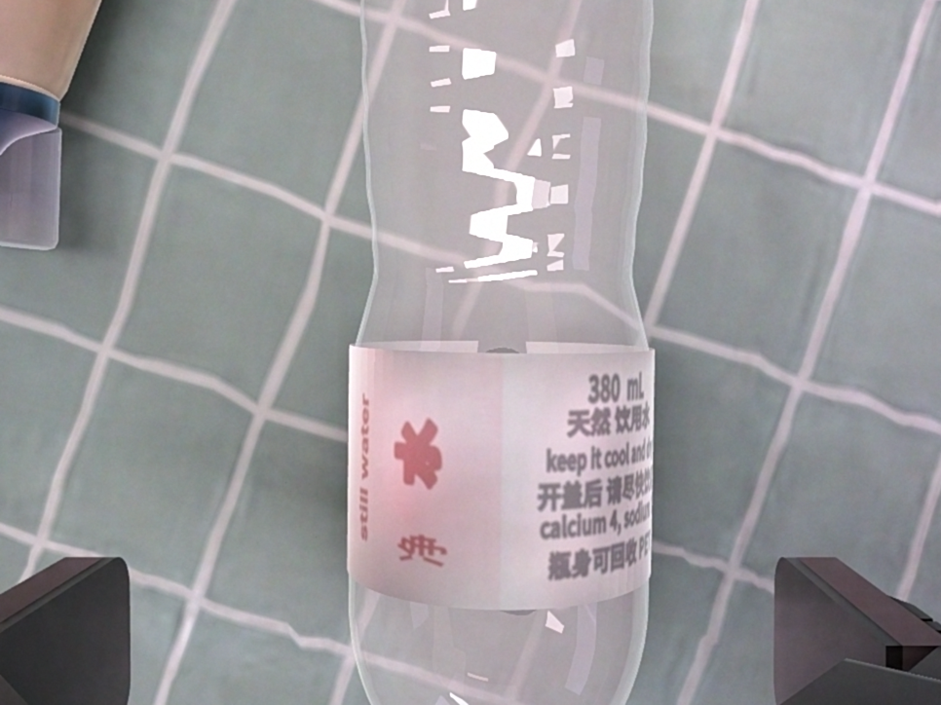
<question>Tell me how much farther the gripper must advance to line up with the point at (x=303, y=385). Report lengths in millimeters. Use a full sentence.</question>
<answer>Ignoring sideways offset, the point at (x=303, y=385) is ahead of the fingertips along the tool axis by 91 millimeters.</answer>
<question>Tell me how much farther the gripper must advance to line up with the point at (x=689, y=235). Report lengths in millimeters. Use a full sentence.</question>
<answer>Ignoring sideways offset, the point at (x=689, y=235) is ahead of the fingertips along the tool axis by 92 millimeters.</answer>
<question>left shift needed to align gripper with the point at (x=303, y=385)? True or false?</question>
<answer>true</answer>
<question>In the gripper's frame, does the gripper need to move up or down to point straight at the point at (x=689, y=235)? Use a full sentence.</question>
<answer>For pointing at the point at (x=689, y=235), the required vertical shift in the gripper's frame is up.</answer>
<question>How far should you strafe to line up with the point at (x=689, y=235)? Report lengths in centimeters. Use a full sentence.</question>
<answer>The left/right displacement of the point at (x=689, y=235) relative to the tool tip is 5.0 centimeters right.</answer>
